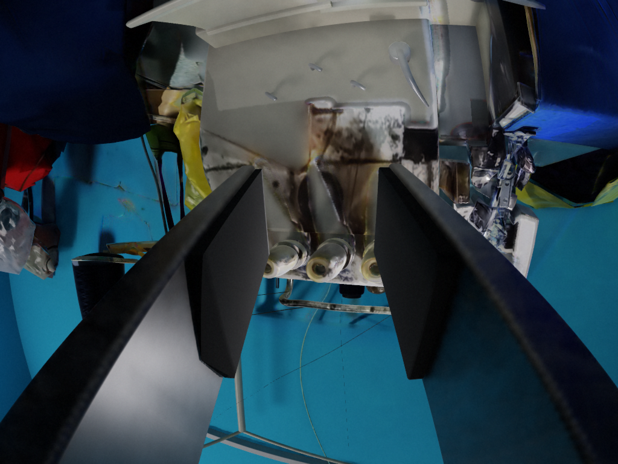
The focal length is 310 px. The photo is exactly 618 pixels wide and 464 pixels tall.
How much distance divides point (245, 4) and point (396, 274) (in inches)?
6.30

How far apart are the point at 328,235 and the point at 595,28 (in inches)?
7.78

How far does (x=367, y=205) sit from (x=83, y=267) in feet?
1.337

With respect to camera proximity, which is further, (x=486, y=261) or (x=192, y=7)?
(x=192, y=7)

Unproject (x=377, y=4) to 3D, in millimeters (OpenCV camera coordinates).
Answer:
(39, -129, 142)

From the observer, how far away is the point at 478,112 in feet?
0.538

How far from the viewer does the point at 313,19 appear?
174 millimetres

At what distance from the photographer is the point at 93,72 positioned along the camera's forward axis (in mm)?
154

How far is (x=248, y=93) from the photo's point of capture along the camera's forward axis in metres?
0.204

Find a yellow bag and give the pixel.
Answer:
(536, 194)

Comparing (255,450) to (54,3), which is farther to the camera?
(255,450)

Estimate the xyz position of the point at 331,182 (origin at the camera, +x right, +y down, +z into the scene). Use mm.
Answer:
(14, -30, 192)

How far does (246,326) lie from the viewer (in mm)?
67

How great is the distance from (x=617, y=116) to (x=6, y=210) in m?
0.934

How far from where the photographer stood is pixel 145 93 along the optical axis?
0.329 meters

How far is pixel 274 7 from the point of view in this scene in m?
0.150

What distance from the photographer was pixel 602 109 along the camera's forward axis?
0.088 m

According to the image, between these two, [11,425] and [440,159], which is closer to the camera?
[11,425]

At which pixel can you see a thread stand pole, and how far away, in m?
[241,423], 0.589 m
